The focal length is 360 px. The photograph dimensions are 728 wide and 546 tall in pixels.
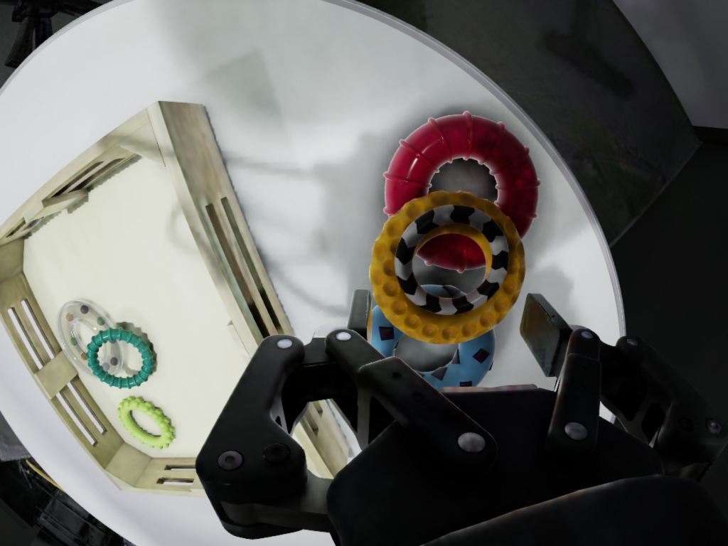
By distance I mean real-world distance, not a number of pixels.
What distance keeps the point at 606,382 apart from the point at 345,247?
0.565ft

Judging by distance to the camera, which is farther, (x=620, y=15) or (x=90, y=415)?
(x=620, y=15)

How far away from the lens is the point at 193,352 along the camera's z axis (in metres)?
0.27

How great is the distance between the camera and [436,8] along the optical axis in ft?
3.33

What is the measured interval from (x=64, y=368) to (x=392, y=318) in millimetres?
345

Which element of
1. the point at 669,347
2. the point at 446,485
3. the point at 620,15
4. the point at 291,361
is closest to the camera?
the point at 446,485

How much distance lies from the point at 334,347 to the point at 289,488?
4.9 cm

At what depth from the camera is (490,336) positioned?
226 mm

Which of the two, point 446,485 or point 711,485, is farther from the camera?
point 711,485

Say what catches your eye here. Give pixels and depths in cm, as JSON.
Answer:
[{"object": "lime green ring", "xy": [126, 409], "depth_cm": 29.1}, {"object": "red ring", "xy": [466, 143], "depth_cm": 18.3}]

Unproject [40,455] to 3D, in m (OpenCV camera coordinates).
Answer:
(-0.574, 0.323, 0.402)

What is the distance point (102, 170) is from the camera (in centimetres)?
21.1

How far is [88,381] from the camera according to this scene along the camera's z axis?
300 millimetres

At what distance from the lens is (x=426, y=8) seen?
1.02m

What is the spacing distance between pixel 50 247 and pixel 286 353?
304 mm

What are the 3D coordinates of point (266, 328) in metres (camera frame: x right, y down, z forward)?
(-0.062, 0.035, 0.222)

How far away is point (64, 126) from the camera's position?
20.9 centimetres

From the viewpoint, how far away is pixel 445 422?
0.07 metres
